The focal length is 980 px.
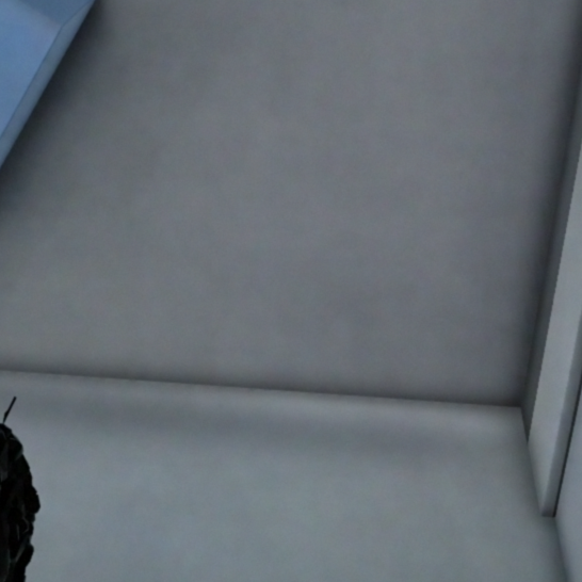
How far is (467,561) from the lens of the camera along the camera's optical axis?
21.0 cm

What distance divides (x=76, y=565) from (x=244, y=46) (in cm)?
11.2

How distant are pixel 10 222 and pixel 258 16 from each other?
0.258ft

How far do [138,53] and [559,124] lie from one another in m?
0.093

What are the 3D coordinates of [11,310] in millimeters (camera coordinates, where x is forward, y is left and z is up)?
(251, 68, -4)

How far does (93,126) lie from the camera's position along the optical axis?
0.222 m

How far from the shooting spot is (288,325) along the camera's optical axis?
0.246 meters

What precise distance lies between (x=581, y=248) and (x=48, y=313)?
131mm

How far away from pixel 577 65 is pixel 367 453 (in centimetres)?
10.2

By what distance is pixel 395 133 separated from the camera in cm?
21.6

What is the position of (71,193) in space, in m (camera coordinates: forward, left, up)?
(0.232, 0.050, 0.023)

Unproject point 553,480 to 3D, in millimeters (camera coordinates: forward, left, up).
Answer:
(214, -57, -41)

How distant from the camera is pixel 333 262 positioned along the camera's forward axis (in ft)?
0.771

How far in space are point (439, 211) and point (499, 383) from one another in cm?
5.1

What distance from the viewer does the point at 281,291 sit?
240 millimetres

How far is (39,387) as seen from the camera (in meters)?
0.255

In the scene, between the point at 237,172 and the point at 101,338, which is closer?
the point at 237,172

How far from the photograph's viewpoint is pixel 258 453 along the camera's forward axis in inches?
9.32

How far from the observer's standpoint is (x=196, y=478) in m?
0.230
